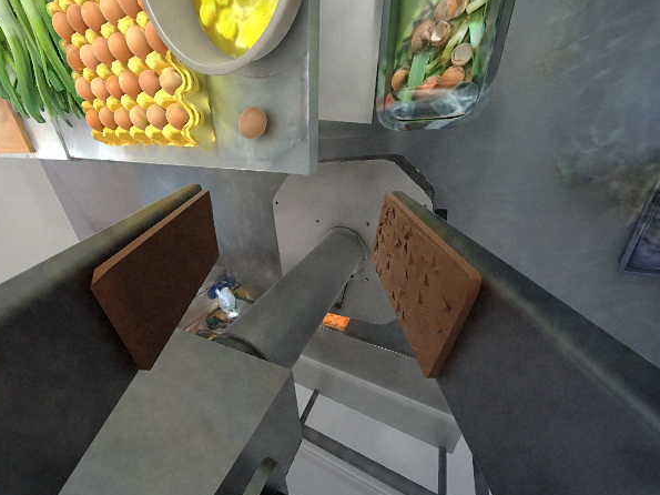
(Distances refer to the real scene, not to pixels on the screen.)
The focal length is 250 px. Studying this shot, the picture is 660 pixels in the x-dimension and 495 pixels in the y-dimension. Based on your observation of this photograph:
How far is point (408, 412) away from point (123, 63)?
1755 millimetres

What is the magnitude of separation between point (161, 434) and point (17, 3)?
802mm

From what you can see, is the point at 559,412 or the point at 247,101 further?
the point at 247,101

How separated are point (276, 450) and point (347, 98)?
3.265 ft

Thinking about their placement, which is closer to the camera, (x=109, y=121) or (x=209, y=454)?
(x=209, y=454)

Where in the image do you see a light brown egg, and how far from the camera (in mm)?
[255,122], 386 mm

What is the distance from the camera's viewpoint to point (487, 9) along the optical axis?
1.773ft

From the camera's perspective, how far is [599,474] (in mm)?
25

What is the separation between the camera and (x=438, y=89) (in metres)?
0.599

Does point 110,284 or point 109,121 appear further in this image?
point 109,121

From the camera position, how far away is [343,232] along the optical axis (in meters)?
0.900

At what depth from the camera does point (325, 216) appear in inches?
36.10

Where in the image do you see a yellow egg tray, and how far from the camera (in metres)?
(195,121), 0.416 metres

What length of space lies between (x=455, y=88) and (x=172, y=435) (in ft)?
2.609

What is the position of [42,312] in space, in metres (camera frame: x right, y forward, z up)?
(-0.036, 0.027, -0.008)

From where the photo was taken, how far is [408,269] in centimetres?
6.2

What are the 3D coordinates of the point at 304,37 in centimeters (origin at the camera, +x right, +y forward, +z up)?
(-4.0, 35.2, 29.1)

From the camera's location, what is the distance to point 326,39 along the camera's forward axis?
0.857 meters

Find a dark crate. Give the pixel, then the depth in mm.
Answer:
(627,269), 948 mm

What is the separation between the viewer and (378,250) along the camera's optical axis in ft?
0.280
